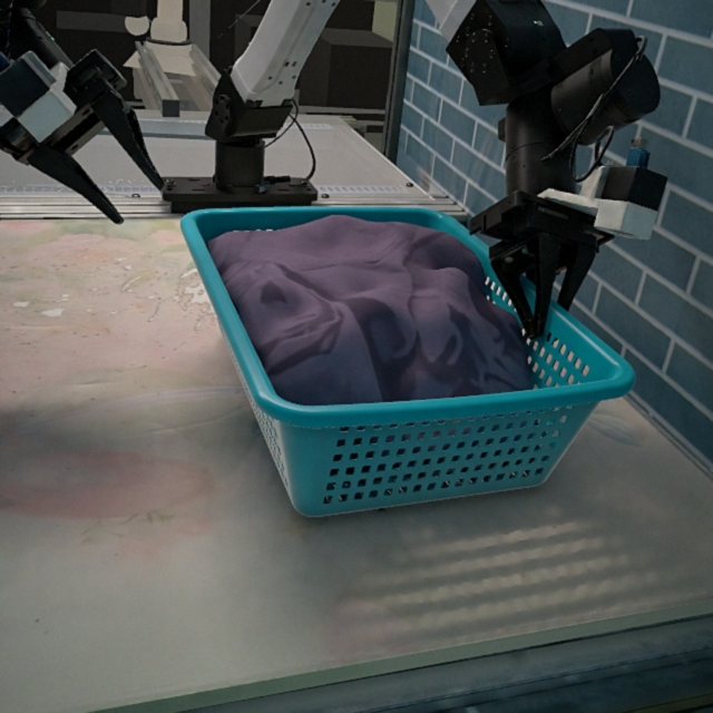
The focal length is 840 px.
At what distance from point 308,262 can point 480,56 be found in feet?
0.722

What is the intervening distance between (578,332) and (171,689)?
36.4cm

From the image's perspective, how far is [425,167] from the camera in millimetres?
1289

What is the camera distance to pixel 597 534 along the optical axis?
571mm

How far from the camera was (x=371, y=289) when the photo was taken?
0.641m

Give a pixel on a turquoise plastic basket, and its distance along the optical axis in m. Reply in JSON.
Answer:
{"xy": [310, 465], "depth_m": 0.514}

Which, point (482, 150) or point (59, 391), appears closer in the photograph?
point (59, 391)

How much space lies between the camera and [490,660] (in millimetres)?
484

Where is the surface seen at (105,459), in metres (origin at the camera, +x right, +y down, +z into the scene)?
(-0.177, 0.073, 0.590)

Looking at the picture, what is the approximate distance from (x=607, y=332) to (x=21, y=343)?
566 mm

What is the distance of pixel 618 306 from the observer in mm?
840

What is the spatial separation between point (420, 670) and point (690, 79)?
54.7 centimetres

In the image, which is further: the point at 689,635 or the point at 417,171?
the point at 417,171

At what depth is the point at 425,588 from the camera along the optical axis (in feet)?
1.670

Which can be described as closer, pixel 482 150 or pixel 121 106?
pixel 121 106

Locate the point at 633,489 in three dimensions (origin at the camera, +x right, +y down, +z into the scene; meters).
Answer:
(0.206, 0.099, 0.622)

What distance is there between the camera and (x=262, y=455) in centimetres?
61.3

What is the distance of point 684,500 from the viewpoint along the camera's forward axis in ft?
2.020
